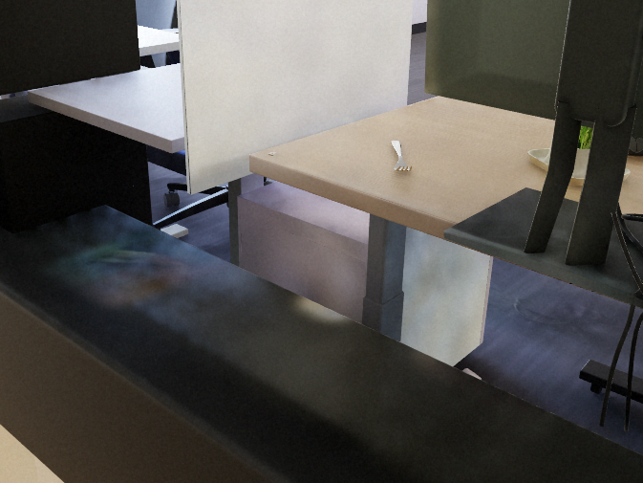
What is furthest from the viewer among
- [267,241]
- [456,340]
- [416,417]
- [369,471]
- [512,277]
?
[512,277]

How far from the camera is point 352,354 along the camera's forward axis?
134.6cm

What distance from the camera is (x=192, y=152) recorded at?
1379mm

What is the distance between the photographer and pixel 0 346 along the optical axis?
1.63 meters

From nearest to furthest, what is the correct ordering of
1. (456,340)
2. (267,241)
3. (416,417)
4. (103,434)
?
(416,417), (103,434), (267,241), (456,340)

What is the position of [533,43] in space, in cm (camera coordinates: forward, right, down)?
(93.3, 26.6, -24.9)

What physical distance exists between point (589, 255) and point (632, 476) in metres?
0.42

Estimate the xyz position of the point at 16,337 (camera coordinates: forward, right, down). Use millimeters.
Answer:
(1553, -632, 198)

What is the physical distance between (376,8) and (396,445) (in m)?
0.99

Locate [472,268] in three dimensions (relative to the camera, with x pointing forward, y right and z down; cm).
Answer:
(190.1, 38.3, 6.7)

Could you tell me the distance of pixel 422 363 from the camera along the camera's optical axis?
4.344ft

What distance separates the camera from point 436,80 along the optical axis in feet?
3.55

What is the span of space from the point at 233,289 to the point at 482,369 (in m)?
0.83

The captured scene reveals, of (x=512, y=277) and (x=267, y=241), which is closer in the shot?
(x=267, y=241)

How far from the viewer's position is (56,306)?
58.05 inches

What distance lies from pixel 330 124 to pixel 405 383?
0.65 m

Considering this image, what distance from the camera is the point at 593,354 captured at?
212.2 cm

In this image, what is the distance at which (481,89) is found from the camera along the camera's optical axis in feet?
3.38

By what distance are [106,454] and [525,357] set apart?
118.8 centimetres

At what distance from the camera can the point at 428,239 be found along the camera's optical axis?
5.512ft

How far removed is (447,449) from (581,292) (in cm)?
148.2

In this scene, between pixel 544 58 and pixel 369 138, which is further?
pixel 369 138

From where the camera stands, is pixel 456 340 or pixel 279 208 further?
pixel 456 340
